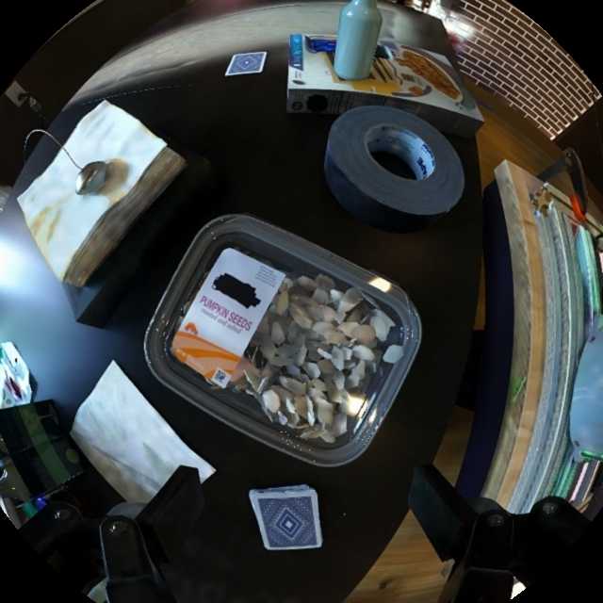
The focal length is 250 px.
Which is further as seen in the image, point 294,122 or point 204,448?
point 294,122

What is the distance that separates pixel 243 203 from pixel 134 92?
0.401 m

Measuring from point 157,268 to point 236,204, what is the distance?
110 mm

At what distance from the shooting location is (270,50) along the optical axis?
0.303 metres

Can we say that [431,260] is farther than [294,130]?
No

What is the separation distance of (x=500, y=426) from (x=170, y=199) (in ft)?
1.475

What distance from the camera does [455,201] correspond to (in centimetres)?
20.6

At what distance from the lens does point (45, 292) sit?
0.233 metres

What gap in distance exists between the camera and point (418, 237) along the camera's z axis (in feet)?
0.819

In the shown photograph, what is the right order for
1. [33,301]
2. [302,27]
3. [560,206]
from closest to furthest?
1. [560,206]
2. [33,301]
3. [302,27]

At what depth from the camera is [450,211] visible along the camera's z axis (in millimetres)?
256

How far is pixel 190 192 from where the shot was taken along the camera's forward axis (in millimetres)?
220

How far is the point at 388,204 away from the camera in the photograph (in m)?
0.202

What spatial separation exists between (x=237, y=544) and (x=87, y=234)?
0.371 m

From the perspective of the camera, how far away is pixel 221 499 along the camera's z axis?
0.206m

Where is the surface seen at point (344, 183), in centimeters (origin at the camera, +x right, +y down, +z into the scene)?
(4.0, -11.1, 21.6)

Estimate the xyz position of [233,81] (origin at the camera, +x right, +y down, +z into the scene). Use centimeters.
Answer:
(-11.0, -35.5, 28.5)

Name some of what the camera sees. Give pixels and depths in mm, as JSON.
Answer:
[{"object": "black stand", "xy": [95, 313], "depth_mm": 205}, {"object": "green capped bottle", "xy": [356, 47], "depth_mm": 175}, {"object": "clear container", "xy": [272, 344], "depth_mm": 165}]
